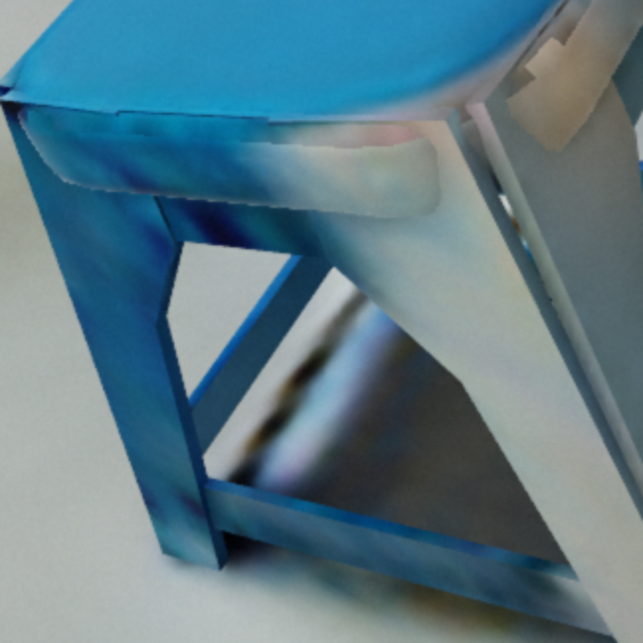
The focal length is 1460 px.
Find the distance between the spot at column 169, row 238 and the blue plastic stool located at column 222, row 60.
That's roughly 7 centimeters.
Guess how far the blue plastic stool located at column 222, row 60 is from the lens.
It's roughly 47 centimeters from the lens.
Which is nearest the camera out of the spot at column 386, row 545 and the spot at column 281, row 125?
The spot at column 281, row 125.
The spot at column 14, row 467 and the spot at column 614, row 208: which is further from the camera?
The spot at column 14, row 467 is farther.
